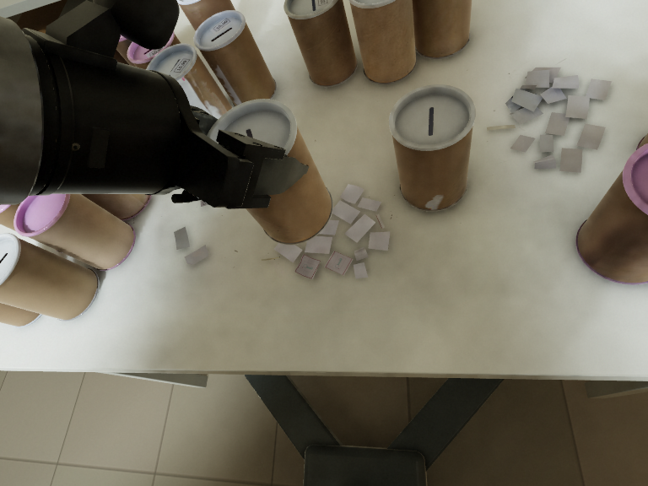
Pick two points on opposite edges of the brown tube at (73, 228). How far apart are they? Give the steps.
Actual size ~ 7.0 cm
Endpoints: (63, 253), (87, 198)
Size in the image = sqrt((87 - 63)**2 + (253 - 198)**2) = 60 px
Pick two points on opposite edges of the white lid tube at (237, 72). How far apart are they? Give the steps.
Actual size ~ 6.8 cm
Endpoints: (220, 83), (263, 57)
Size in the image = sqrt((263 - 220)**2 + (83 - 57)**2) = 50 px
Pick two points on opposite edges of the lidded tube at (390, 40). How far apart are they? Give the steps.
Actual size ~ 6.8 cm
Endpoints: (358, 43), (414, 39)
Size in the image = sqrt((414 - 358)**2 + (43 - 39)**2) = 56 px
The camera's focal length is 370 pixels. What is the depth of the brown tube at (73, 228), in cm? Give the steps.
Distance = focal length * actual size / size in the image = 370 * 7.0 / 60 = 43.2 cm
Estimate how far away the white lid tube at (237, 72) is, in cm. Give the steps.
Distance = focal length * actual size / size in the image = 370 * 6.8 / 50 = 50.3 cm
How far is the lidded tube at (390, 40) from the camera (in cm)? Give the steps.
Distance = focal length * actual size / size in the image = 370 * 6.8 / 56 = 44.9 cm
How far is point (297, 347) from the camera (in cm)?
37.4
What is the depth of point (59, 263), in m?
0.435
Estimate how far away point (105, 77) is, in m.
0.164
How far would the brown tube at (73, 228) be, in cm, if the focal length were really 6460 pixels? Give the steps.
Distance = focal length * actual size / size in the image = 6460 * 7.0 / 60 = 753.7 cm
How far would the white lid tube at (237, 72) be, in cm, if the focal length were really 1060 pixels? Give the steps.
Distance = focal length * actual size / size in the image = 1060 * 6.8 / 50 = 144.2 cm
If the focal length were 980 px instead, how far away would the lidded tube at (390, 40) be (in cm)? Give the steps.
Distance = focal length * actual size / size in the image = 980 * 6.8 / 56 = 119.0 cm
